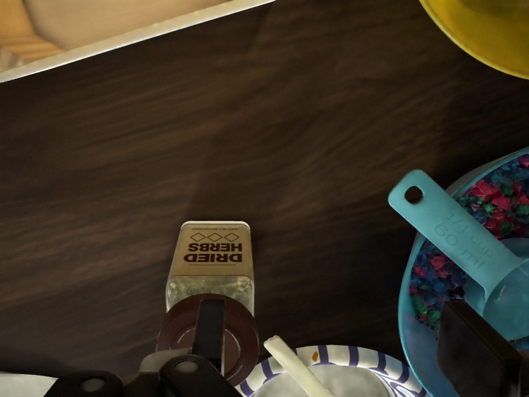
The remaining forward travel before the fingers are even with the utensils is 13 cm.
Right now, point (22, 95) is 22 cm from the gripper tips.
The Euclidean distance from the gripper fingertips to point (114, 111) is 19 cm.
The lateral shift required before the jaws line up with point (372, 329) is 6 cm right.
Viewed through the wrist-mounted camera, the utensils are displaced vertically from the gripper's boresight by 10 cm down.
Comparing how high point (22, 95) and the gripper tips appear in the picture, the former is higher.
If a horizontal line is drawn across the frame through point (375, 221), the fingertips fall below it.
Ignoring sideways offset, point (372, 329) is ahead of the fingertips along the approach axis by 17 cm.
